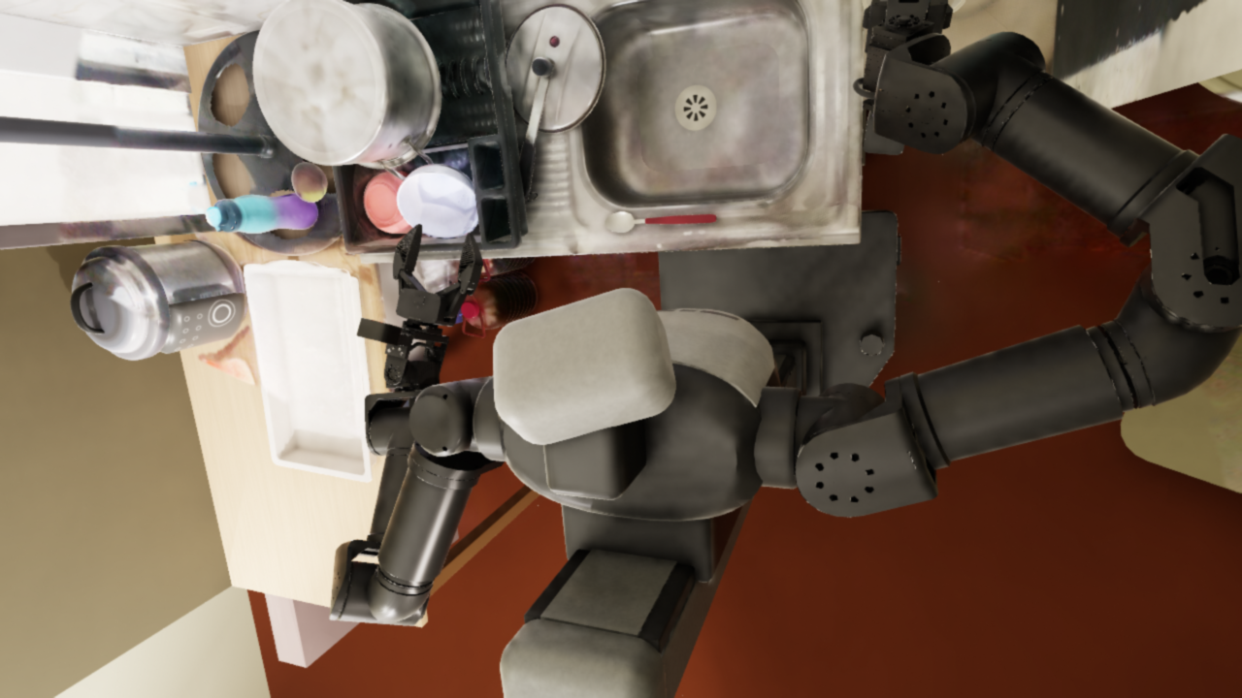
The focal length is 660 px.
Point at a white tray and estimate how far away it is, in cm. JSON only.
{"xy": [304, 432], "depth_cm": 165.4}
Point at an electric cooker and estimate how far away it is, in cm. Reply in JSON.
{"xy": [186, 269], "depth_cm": 147.3}
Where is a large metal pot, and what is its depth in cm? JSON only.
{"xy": [390, 94], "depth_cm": 105.7}
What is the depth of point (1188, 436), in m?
1.646
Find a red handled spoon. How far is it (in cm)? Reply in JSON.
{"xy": [628, 222], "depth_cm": 118.4}
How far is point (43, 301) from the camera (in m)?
1.465
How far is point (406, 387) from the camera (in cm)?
104.7
